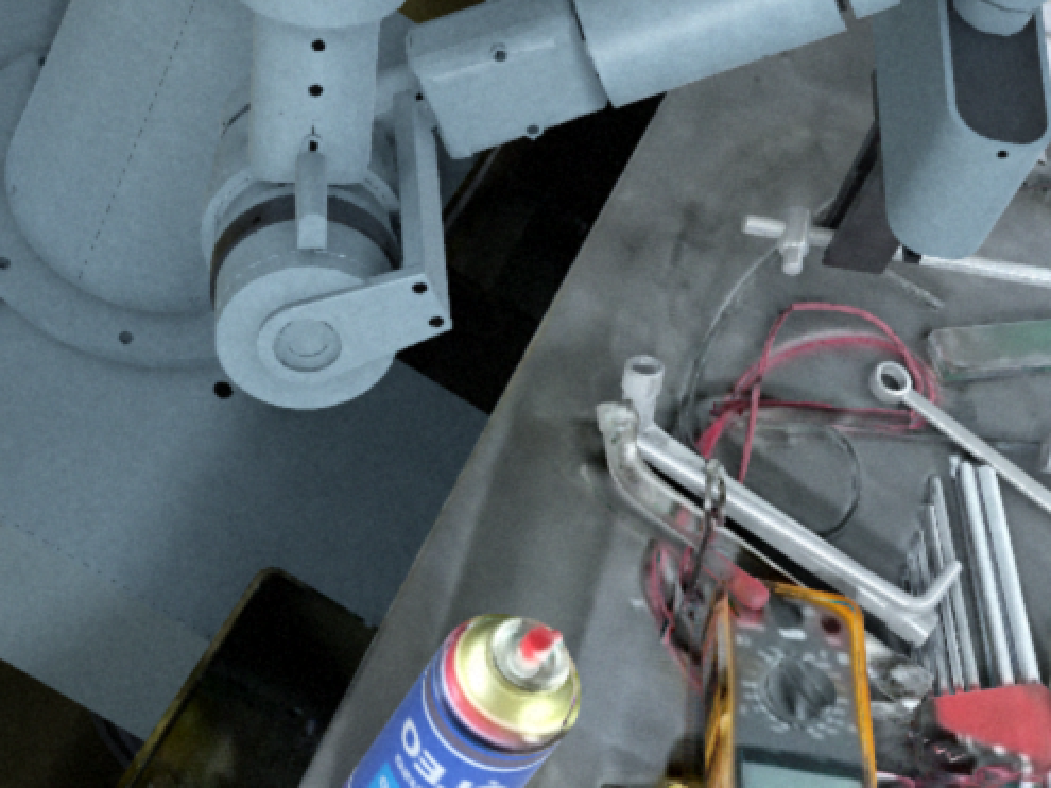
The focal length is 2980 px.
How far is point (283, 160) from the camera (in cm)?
108.8
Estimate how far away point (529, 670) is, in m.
1.072
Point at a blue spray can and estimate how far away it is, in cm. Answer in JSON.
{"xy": [510, 725], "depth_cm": 107.0}
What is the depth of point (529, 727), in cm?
107.3
